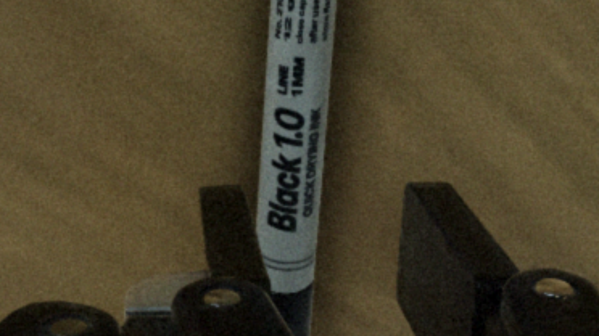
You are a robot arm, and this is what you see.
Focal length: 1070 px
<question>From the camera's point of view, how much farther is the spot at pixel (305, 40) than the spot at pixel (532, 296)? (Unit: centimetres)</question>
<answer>about 5.0 centimeters</answer>
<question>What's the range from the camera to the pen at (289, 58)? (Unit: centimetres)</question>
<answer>about 18.3 centimeters</answer>
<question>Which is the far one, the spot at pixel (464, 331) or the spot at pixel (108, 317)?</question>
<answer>the spot at pixel (464, 331)</answer>
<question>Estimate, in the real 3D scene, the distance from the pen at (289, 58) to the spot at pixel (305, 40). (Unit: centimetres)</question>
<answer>about 0.4 centimeters</answer>
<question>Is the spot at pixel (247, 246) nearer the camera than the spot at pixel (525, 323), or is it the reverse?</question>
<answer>the spot at pixel (525, 323)</answer>
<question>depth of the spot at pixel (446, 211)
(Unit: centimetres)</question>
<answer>about 16.3 centimeters</answer>
